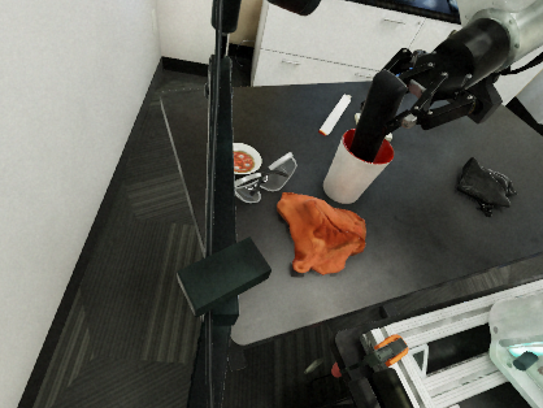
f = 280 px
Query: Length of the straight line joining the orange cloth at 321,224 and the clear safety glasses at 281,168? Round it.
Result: Approx. 15 centimetres.
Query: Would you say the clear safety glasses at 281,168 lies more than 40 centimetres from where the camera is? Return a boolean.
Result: True
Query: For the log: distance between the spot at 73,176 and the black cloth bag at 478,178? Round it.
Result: Approx. 124 centimetres.
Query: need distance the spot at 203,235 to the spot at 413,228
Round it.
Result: Approx. 40 centimetres.
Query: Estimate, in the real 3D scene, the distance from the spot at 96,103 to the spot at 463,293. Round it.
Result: Approx. 199 centimetres.
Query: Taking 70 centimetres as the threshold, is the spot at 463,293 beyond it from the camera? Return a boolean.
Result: True
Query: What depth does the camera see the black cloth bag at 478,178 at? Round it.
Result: Approx. 68 centimetres.
